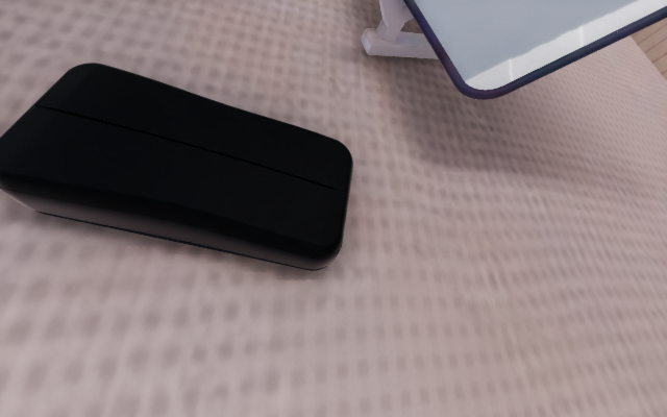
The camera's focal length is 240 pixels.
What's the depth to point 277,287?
~0.090 m.
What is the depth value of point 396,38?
~0.162 m.
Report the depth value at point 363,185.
~0.120 m.
